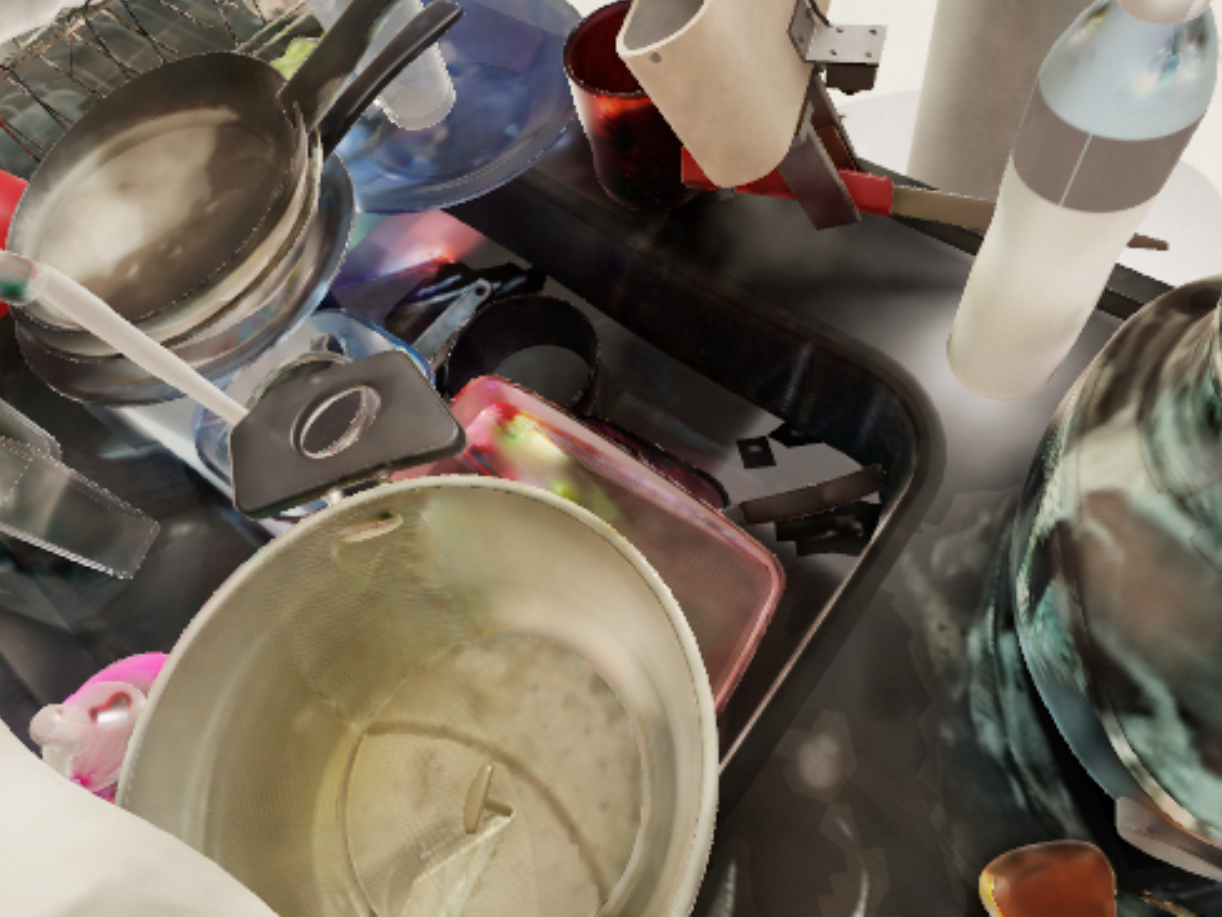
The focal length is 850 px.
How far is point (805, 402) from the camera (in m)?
0.57
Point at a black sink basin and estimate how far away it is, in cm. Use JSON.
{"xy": [817, 382], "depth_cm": 54.1}
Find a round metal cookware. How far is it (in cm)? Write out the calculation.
Location: (494, 755)
Opposite edges: (350, 776), (643, 776)
Apparent span = 643 - 350 = 293 px
Physical span ~ 11.1 cm
Distance = focal length * physical span / apparent span = 850 * 11.1 / 293 = 32.2 cm
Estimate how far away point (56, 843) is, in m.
0.21
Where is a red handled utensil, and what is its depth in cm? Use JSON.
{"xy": [937, 204], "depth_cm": 47.9}
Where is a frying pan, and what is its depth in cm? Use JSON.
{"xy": [181, 144], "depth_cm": 55.4}
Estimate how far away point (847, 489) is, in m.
0.53
